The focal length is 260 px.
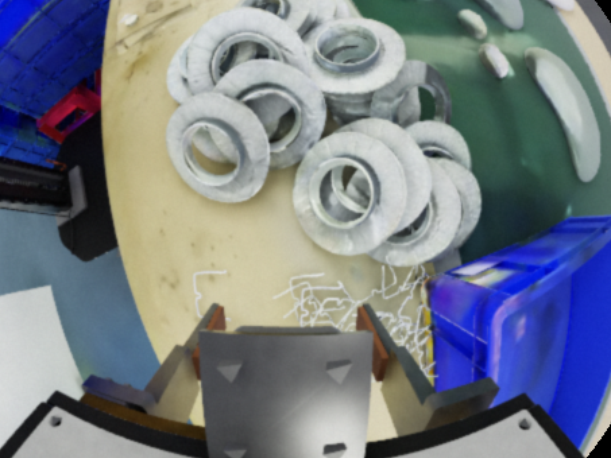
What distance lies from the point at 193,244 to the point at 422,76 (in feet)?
1.09

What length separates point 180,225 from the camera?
292mm

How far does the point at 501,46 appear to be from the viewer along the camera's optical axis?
0.31 m

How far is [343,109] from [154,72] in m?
0.29

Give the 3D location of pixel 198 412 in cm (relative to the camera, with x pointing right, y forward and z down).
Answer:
(-15.4, 29.4, 27.5)

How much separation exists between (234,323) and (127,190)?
0.23m

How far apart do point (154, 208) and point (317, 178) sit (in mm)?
209

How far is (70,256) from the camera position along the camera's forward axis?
0.99 meters

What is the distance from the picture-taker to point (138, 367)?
3.292 ft

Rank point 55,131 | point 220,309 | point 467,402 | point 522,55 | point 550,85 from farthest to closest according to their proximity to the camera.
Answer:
point 55,131 > point 522,55 > point 550,85 > point 220,309 > point 467,402

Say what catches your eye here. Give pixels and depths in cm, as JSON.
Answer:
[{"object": "piled ring", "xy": [358, 154], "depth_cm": 24.3}]

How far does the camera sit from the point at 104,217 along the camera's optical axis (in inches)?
26.53

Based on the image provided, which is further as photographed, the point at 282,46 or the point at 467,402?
the point at 282,46

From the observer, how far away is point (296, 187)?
0.944ft

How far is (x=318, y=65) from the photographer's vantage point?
0.791 feet

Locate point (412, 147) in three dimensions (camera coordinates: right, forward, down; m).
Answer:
(0.104, 0.229, -0.078)

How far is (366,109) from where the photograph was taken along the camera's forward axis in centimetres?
25.7

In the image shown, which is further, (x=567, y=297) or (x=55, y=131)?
(x=55, y=131)
